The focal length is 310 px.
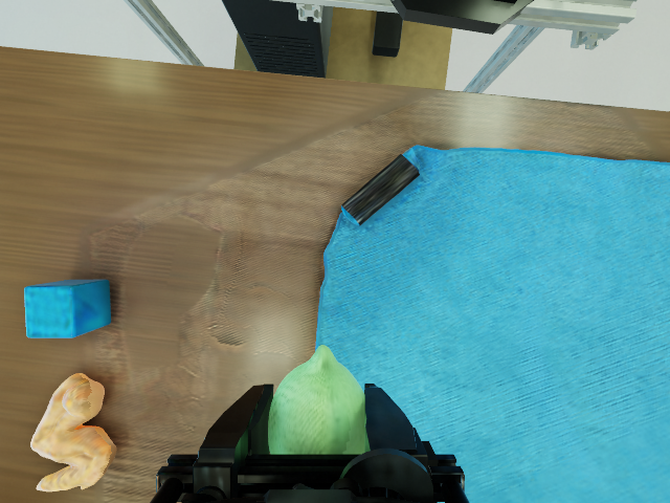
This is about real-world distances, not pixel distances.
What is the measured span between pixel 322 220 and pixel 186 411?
0.156 metres

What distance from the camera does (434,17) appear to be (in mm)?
239

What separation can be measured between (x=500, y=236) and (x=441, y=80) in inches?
26.52

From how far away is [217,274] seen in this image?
0.203 metres

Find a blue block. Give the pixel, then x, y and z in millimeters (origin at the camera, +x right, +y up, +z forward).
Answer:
(57,319), at (-157, -38, 175)

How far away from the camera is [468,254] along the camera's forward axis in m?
0.196

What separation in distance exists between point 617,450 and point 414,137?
0.238m

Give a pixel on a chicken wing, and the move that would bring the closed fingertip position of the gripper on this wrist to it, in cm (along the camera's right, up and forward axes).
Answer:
(90,457), offset (-14.6, -5.5, 4.8)

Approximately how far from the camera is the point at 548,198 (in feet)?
0.635

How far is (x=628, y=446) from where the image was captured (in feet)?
0.654

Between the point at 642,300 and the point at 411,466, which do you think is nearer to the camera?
the point at 411,466

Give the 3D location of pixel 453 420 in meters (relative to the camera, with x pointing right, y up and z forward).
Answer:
(0.077, -0.109, 0.201)

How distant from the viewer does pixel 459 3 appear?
23.4 centimetres

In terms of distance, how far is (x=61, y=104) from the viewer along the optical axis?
0.200 metres

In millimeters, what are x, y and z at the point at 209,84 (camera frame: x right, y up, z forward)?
(-79, 106, 197)

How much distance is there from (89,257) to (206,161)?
100 millimetres

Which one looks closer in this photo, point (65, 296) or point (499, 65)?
point (65, 296)

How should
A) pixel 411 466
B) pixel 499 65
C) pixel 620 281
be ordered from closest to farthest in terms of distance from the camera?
pixel 411 466 → pixel 620 281 → pixel 499 65

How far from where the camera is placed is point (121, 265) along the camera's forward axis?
20.4cm
